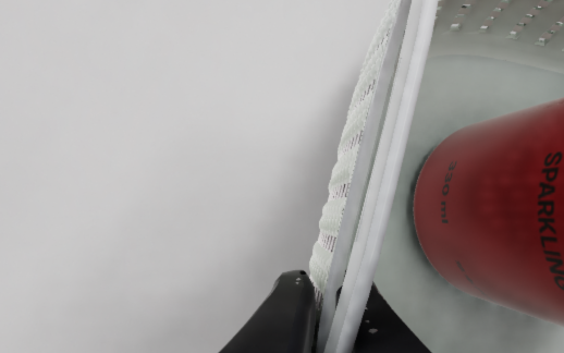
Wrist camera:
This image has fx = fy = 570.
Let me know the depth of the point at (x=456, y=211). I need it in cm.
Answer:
14.4 centimetres
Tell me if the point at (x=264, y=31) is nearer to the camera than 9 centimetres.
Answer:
no
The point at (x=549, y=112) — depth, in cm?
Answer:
12.0 centimetres
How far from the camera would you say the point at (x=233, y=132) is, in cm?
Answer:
22.4 centimetres
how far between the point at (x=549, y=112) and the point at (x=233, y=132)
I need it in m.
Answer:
0.129 metres
